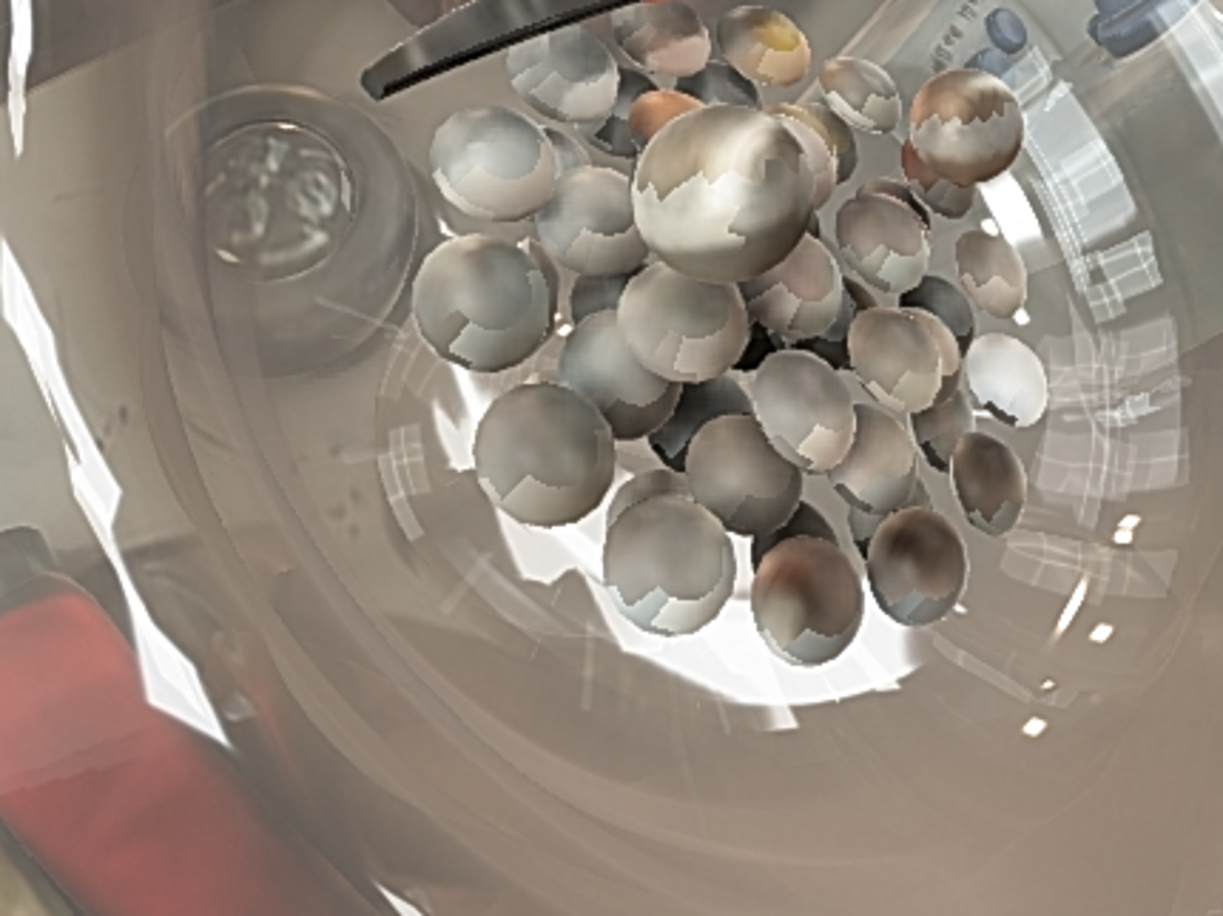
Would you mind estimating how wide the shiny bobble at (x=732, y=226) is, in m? Something like 0.019 m.
